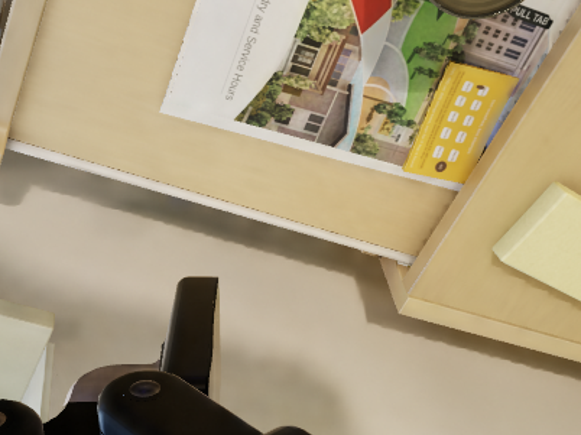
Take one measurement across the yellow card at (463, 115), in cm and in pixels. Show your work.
Physical size ≈ 8.7 cm
Endpoints: (436, 177), (484, 69)
Size in the image = √((484 − 436)² + (177 − 69)²) = 118 px
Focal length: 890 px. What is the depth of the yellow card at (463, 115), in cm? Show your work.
Depth = focal length × physical size / size in the image = 890 × 8.7 / 118 = 65.6 cm
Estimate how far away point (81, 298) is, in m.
0.679
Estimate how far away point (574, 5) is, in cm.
59.5
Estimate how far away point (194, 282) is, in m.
0.149
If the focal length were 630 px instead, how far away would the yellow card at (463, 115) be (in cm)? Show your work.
Depth = focal length × physical size / size in the image = 630 × 8.7 / 118 = 46.4 cm
